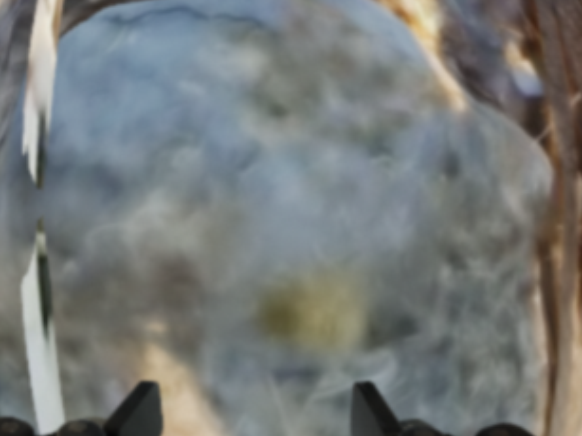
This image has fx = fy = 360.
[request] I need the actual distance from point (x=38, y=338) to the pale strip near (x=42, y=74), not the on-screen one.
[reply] The direct distance between point (x=38, y=338) and the pale strip near (x=42, y=74) works out to 18.8 cm.
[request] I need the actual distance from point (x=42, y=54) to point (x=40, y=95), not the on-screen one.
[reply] The direct distance between point (x=42, y=54) and point (x=40, y=95) works out to 3.7 cm.
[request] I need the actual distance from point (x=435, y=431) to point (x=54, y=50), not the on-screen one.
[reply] The direct distance between point (x=435, y=431) and point (x=54, y=50) works out to 30.4 cm.
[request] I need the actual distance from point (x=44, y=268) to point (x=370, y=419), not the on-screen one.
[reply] The direct distance between point (x=44, y=268) and point (x=370, y=419) works out to 21.4 cm.
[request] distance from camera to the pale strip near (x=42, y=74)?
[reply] The pale strip near (x=42, y=74) lies at roughly 20.3 cm from the camera.
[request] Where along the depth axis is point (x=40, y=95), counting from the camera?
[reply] Looking through the camera, point (x=40, y=95) is about 20.2 cm away.
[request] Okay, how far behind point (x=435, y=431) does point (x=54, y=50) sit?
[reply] Point (x=54, y=50) is more remote from the camera than point (x=435, y=431) by 13.4 cm.
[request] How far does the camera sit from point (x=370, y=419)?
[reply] Relative to the camera, point (x=370, y=419) sits at a depth of 9.1 cm.
